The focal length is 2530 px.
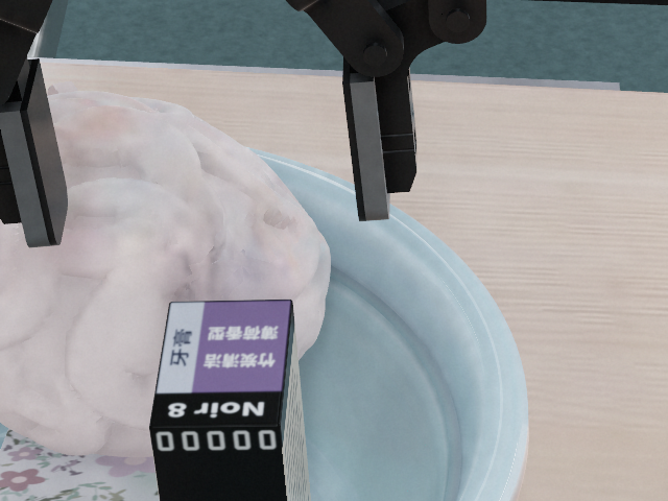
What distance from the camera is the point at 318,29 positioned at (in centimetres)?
225.6

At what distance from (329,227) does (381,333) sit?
3.4cm

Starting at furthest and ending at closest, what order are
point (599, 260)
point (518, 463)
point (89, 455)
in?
1. point (599, 260)
2. point (89, 455)
3. point (518, 463)

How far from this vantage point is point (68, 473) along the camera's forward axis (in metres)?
0.649

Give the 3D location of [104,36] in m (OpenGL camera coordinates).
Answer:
(-0.203, 0.190, -2.242)

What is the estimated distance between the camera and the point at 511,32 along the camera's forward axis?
2257 millimetres

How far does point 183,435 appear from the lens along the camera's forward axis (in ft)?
1.903

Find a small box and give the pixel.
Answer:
[242, 385]

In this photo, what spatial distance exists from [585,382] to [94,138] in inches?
7.37

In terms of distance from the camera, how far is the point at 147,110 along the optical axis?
65.0 cm

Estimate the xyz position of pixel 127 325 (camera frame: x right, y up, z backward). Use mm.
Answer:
(-51, -18, -623)

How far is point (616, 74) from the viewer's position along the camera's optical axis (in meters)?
2.207

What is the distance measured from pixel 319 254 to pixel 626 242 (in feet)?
0.566

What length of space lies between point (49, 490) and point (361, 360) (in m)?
0.095

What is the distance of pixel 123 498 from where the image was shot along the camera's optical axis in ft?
2.080

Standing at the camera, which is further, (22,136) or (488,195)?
(488,195)

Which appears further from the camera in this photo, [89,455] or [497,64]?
[497,64]

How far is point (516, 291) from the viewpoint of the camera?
2.555ft
